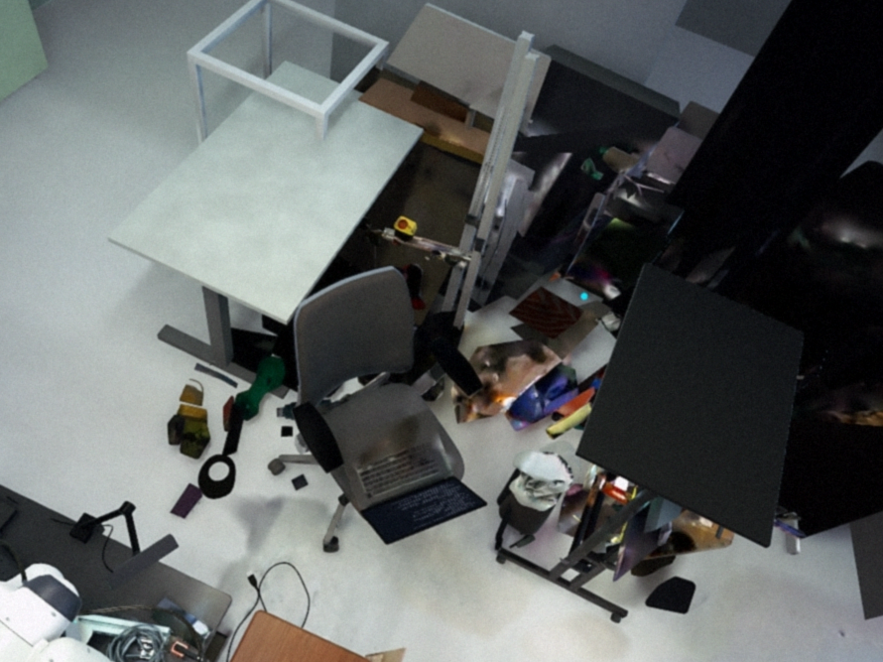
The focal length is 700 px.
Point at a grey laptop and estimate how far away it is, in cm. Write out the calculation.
Position in the image: (391, 488)
Edge pixels: (354, 495), (447, 458)
Apparent span = sqrt((447 - 354)**2 + (495 - 458)**2) = 100 px
Real span ~ 34.5 cm
Distance from the camera = focal length * real span / apparent span = 700 * 34.5 / 100 = 241.5 cm
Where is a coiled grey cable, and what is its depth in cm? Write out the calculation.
Position in the image: (154, 657)
Edge pixels: (108, 644), (163, 644)
Apparent span = 163 - 108 = 55 px
Real span ~ 14.3 cm
Distance from the camera = focal length * real span / apparent span = 700 * 14.3 / 55 = 182.0 cm
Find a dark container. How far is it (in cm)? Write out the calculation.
Position in the image: (530, 520)
Edge pixels: (497, 502), (538, 530)
Apparent span = sqrt((538 - 497)**2 + (530 - 502)**2) = 50 px
Real span ~ 20.5 cm
Distance from the camera = focal length * real span / apparent span = 700 * 20.5 / 50 = 287.0 cm
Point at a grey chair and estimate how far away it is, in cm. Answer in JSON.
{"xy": [334, 345], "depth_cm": 235.8}
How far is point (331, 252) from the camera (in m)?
2.718
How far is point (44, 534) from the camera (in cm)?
199.4
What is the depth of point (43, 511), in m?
2.028
